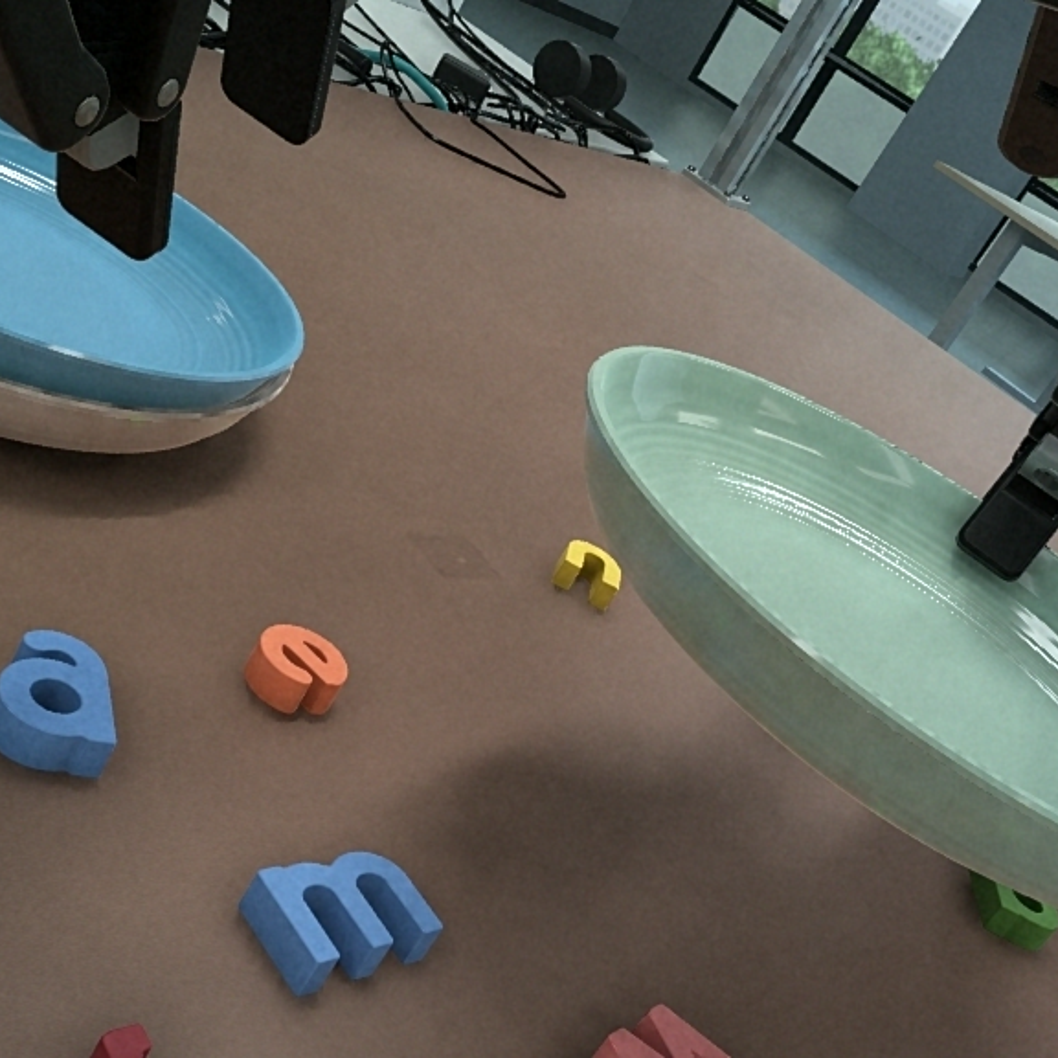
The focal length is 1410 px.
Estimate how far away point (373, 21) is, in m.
1.31
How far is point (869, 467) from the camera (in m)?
0.42
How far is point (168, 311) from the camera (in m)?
0.49
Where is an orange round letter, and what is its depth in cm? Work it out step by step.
Location: (318, 665)
Edge pixels: (253, 650), (337, 692)
Apparent size = sqrt((337 - 253)**2 + (692 - 650)**2) = 94 px
Real size ~ 2.4 cm
Depth = focal length * real size / apparent size = 1410 * 2.4 / 94 = 36.0 cm
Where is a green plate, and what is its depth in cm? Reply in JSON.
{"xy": [752, 506], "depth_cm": 38.8}
